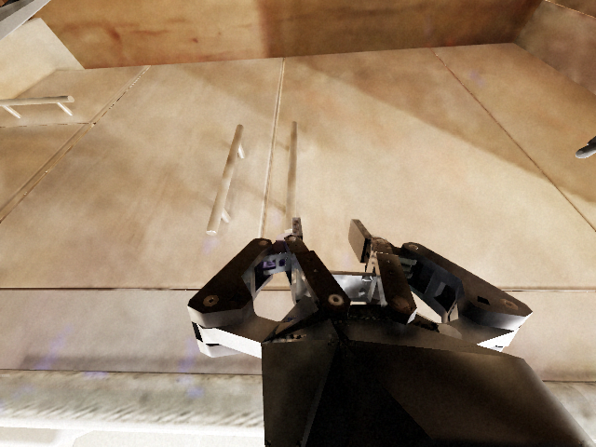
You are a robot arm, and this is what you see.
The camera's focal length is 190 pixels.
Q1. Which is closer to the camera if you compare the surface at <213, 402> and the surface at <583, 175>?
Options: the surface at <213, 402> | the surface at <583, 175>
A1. the surface at <213, 402>

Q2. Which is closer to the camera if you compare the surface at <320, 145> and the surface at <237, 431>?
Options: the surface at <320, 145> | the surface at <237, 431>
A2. the surface at <237, 431>

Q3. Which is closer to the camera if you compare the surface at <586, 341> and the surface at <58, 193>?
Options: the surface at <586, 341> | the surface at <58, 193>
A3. the surface at <586, 341>

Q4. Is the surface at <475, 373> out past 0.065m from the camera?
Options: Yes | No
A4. No

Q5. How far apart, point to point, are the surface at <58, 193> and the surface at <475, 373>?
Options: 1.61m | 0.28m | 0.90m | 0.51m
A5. 0.51m

